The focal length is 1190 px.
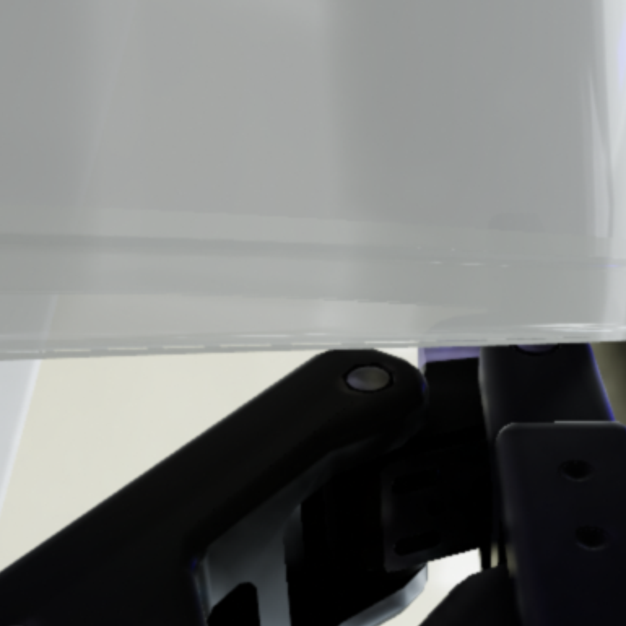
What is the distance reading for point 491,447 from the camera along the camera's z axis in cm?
11.2

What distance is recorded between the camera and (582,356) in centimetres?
12.3

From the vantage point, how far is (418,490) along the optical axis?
0.122 m

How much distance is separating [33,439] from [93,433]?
0.065 meters

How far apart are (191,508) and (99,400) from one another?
1.147m

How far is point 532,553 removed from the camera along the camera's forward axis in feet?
0.294

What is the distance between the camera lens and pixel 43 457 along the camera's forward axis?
120.5 cm

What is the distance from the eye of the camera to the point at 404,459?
0.394 feet

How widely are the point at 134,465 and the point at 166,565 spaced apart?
119.4 centimetres

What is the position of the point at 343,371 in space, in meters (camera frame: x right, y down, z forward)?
(0.003, 0.006, 0.124)

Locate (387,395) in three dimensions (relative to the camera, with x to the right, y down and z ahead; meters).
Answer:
(0.008, 0.008, 0.119)

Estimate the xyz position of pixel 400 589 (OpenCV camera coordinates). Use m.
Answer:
(0.009, 0.030, 0.127)

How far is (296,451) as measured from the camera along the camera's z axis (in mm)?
111

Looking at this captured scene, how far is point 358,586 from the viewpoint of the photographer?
0.128 m

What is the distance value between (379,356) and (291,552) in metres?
0.023

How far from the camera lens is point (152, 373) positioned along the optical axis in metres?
1.258

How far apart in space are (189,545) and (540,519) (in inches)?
1.14
